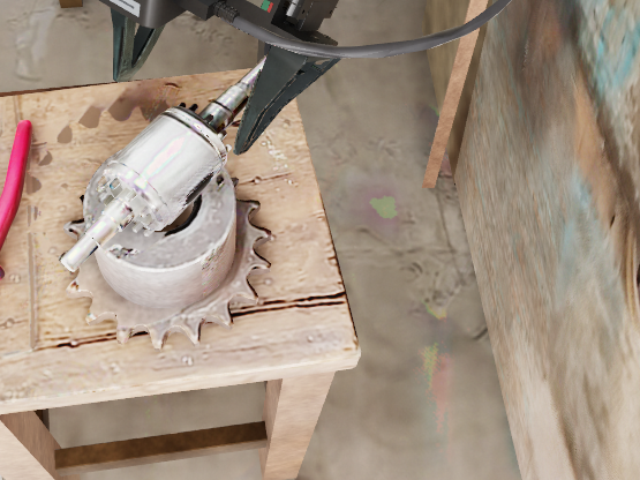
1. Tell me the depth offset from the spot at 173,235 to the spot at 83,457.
28 cm
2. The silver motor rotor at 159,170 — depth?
47 cm
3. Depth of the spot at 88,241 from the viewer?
47 cm
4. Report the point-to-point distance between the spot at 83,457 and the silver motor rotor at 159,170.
43 cm
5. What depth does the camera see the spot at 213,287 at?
56 cm
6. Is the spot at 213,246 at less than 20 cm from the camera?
no
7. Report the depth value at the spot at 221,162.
50 cm
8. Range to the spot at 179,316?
55 cm
